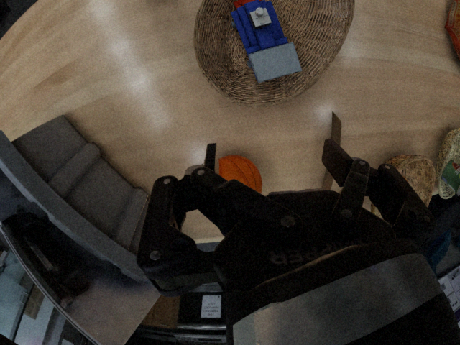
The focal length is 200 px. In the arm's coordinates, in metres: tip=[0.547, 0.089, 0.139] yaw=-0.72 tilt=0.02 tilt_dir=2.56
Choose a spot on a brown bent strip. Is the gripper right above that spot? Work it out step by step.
Brown bent strip: at (338, 129)
Going straight down, the gripper lands at: (252, 102)
Gap right in the image: about 0.124 m
Gap up in the image: about -0.031 m
Image right, in the arm's axes = (cos(yaw), sin(yaw)) = (cos(-0.72), sin(-0.72)) = (0.752, -0.659)
Image up, in the arm's axes = (-sin(yaw), cos(yaw)) = (0.659, 0.752)
Move = gap right * image right + gap up * image up = 0.124 * (0.752, -0.659) + (-0.031) * (0.659, 0.752) = (0.073, -0.105) m
New position = tip + move = (0.547, 0.089) + (0.073, -0.105) = (0.620, -0.016) m
Length of the move = sqrt(0.073^2 + (-0.105)^2) = 0.128 m
Lined up (within 0.02 m)? 0.128 >= 0.02, so no
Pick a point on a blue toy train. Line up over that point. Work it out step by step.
Blue toy train: at (260, 31)
Going straight down, the gripper lands at: (252, 102)
Gap right in the image: about 0.004 m
Gap up in the image: about 0.095 m
Image right, in the arm's axes = (cos(yaw), sin(yaw)) = (cos(-0.72), sin(-0.72)) = (0.752, -0.659)
Image up, in the arm's axes = (-sin(yaw), cos(yaw)) = (0.659, 0.752)
Move = gap right * image right + gap up * image up = 0.004 * (0.752, -0.659) + 0.095 * (0.659, 0.752) = (0.066, 0.069) m
New position = tip + move = (0.547, 0.089) + (0.066, 0.069) = (0.613, 0.158) m
Length of the move = sqrt(0.066^2 + 0.069^2) = 0.095 m
Lined up already (within 0.02 m)? 0.095 >= 0.02, so no
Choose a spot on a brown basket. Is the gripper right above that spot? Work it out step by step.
Brown basket: at (214, 74)
Going straight down, the gripper lands at: (252, 102)
Gap right in the image: about -0.046 m
Gap up in the image: about 0.048 m
Image right, in the arm's axes = (cos(yaw), sin(yaw)) = (cos(-0.72), sin(-0.72)) = (0.752, -0.659)
Image up, in the arm's axes = (-sin(yaw), cos(yaw)) = (0.659, 0.752)
Move = gap right * image right + gap up * image up = -0.046 * (0.752, -0.659) + 0.048 * (0.659, 0.752) = (-0.003, 0.066) m
New position = tip + move = (0.547, 0.089) + (-0.003, 0.066) = (0.544, 0.155) m
Length of the move = sqrt((-0.003)^2 + 0.066^2) = 0.066 m
Lined up (within 0.02 m)? 0.066 >= 0.02, so no
